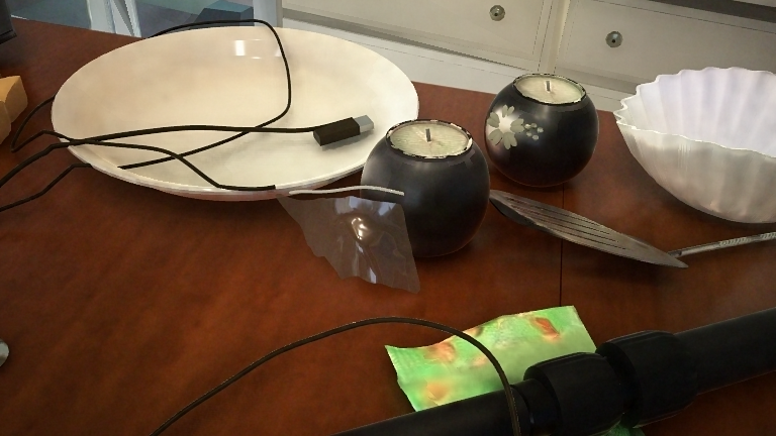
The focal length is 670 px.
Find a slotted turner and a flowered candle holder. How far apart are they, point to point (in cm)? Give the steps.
Slotted turner: pixel (551, 223), depth ≈ 33.6 cm
Flowered candle holder: pixel (544, 133), depth ≈ 37.6 cm
Difference in the image plane ≈ 5.1 cm
Depth difference = 37.6 - 33.6 = 4.0 cm
Distance = √(difference in the image plane² + depth difference²) = √(5.1² + 4.0²) = 6.5 cm
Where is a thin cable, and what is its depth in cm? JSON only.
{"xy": [262, 361], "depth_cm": 25.8}
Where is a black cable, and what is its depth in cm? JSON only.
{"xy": [355, 129], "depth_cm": 41.9}
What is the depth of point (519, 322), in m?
0.296
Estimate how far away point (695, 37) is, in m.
1.361
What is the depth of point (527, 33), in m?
1.486
